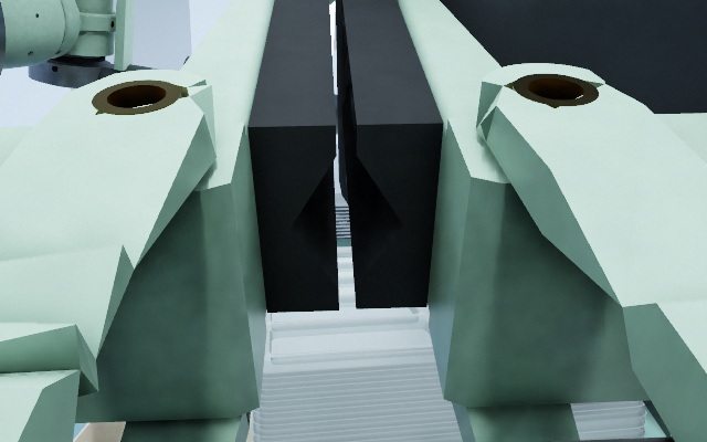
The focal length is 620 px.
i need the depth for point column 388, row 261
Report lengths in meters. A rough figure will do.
0.06
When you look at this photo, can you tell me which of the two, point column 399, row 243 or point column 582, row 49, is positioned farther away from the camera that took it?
point column 582, row 49
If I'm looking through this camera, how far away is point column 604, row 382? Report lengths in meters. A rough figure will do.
0.06
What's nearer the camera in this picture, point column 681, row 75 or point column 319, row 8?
point column 319, row 8
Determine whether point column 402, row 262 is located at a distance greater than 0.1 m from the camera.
No
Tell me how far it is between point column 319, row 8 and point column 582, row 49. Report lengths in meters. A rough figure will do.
0.05
